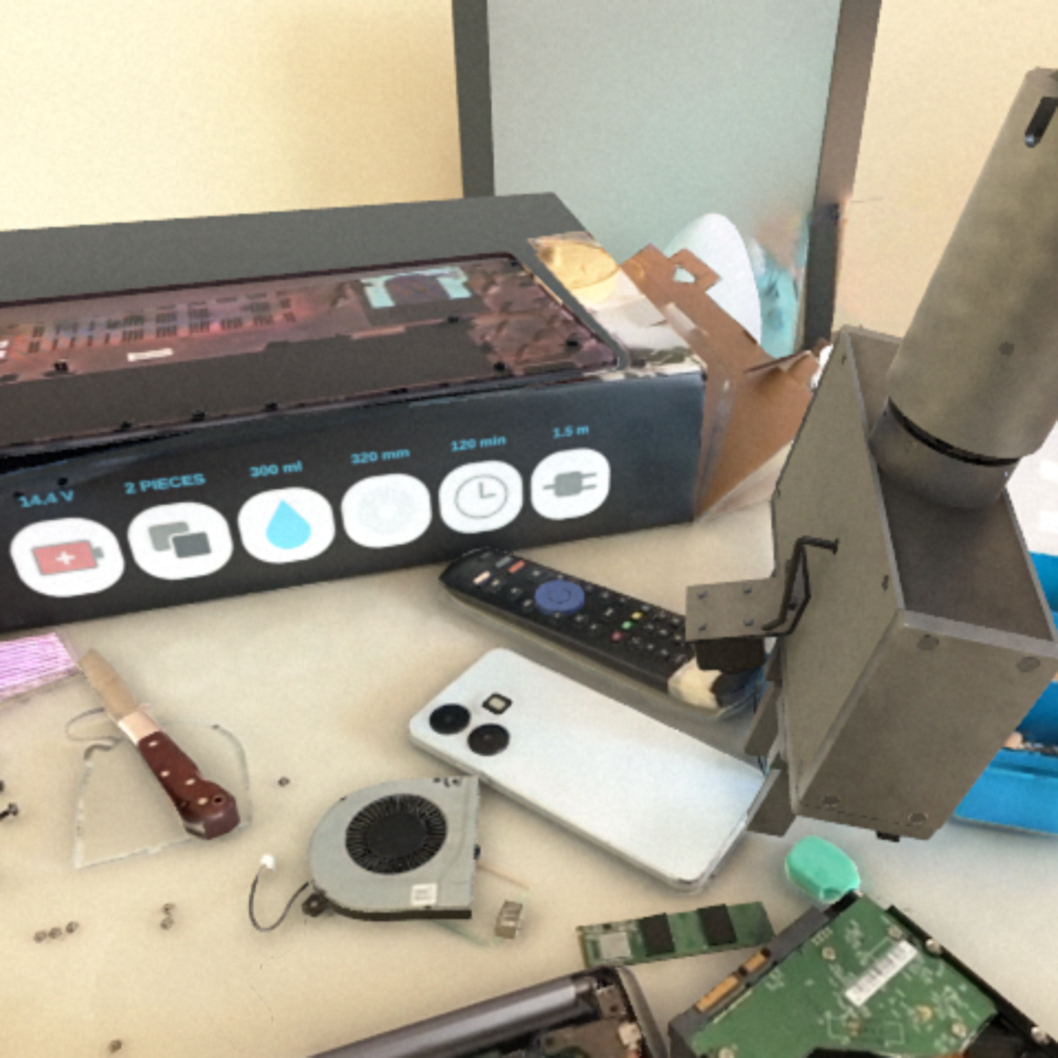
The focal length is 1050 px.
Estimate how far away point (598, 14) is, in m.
1.248
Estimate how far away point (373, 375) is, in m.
0.538
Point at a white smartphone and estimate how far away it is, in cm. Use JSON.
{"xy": [494, 724], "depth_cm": 50.9}
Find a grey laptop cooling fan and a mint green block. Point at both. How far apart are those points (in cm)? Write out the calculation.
Grey laptop cooling fan: at (417, 845), depth ≈ 45.2 cm
Mint green block: at (814, 856), depth ≈ 44.6 cm
Gap across the image ≈ 17.0 cm
Depth gap = 45.2 − 44.6 = 0.6 cm
Total distance = √(gap across the image² + depth gap²) = √(17.0² + 0.6²) = 17.0 cm
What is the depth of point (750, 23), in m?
1.308
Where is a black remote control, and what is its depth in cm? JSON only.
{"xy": [501, 589], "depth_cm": 58.0}
